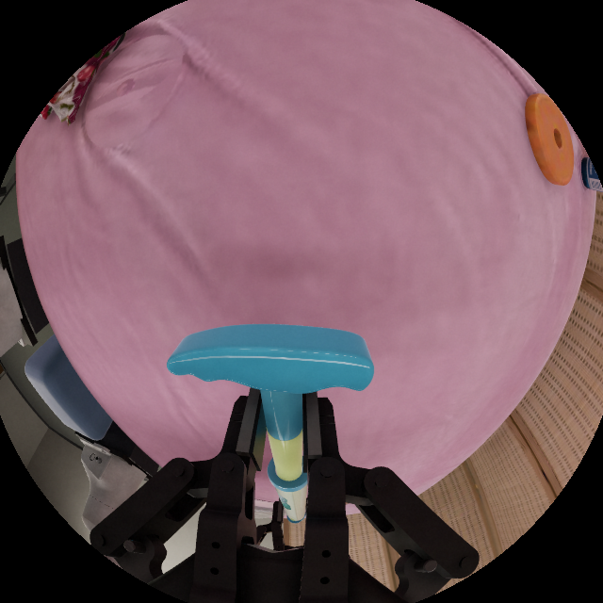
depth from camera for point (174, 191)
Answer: 0.100 m
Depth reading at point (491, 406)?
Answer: 0.224 m
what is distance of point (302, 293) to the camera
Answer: 0.132 m
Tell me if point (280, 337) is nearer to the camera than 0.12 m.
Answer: yes
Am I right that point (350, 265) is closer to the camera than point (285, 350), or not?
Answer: no
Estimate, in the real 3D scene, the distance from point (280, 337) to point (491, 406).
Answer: 0.366 m
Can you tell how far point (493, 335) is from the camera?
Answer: 0.156 m
